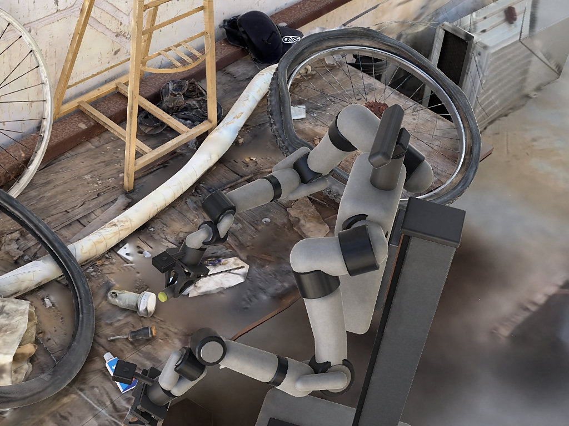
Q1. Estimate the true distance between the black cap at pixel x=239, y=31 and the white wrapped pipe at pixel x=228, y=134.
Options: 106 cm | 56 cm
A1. 56 cm

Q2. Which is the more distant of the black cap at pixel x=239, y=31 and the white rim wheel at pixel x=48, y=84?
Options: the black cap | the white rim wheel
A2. the black cap

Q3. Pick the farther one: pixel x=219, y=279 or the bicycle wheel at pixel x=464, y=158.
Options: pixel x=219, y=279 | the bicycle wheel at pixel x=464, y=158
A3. the bicycle wheel at pixel x=464, y=158

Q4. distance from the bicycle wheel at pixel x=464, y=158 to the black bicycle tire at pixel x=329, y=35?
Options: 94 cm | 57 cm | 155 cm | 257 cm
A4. 57 cm

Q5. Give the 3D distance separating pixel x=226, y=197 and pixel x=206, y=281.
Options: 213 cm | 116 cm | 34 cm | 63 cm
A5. 34 cm

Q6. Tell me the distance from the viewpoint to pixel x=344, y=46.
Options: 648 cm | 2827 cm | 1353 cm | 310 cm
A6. 310 cm

